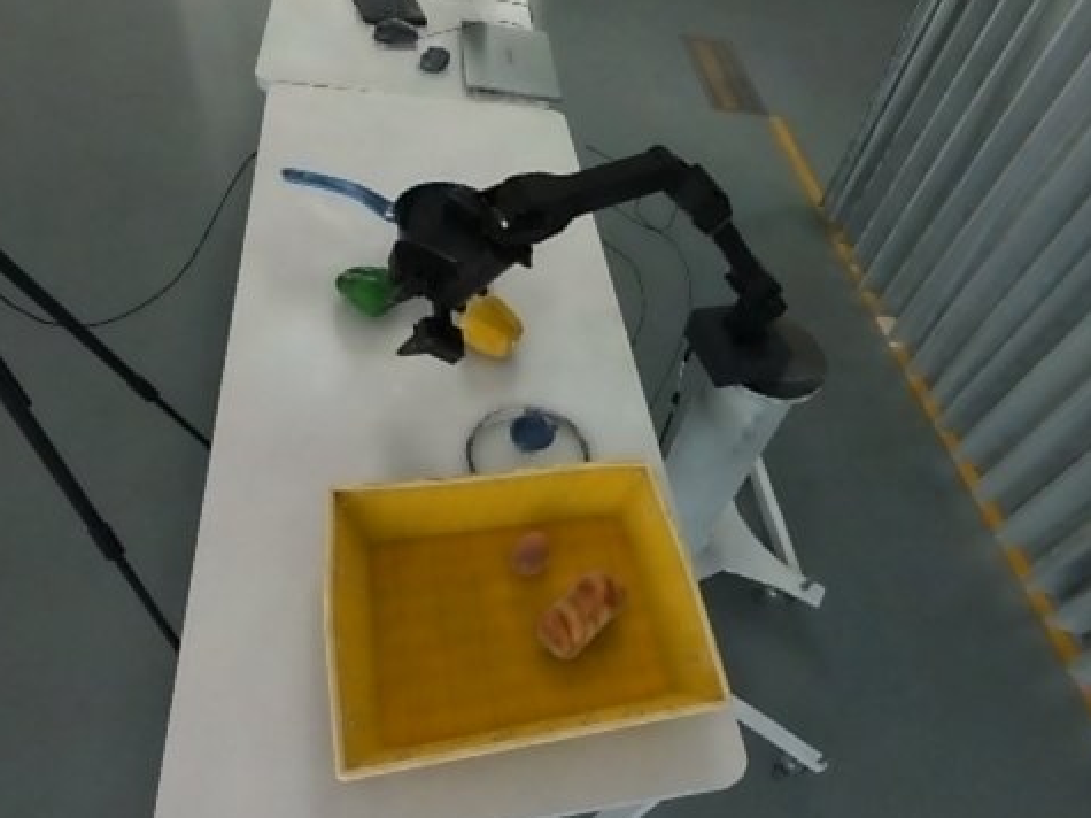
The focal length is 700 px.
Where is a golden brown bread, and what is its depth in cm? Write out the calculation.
Pixel: (605, 587)
Opposite edges: (546, 647), (617, 576)
Size in the image = sqrt((617 - 546)^2 + (647 - 576)^2) = 100 px
Actual size ≈ 11.7 cm
Distance from the camera = focal length * actual size / size in the image = 700 * 11.7 / 100 = 81.9 cm
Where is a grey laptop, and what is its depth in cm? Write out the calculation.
Pixel: (490, 72)
Opposite edges: (462, 55), (555, 66)
Size in the image = sqrt((555 - 462)^2 + (66 - 55)^2) = 94 px
Actual size ≈ 21.4 cm
Distance from the camera = focal length * actual size / size in the image = 700 * 21.4 / 94 = 159.4 cm
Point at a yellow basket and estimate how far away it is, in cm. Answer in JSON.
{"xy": [439, 593], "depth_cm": 83.0}
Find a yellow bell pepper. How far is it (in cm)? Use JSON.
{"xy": [485, 315], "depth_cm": 104.0}
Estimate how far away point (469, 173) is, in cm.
135.5
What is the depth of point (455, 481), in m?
0.854
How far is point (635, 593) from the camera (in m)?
0.881
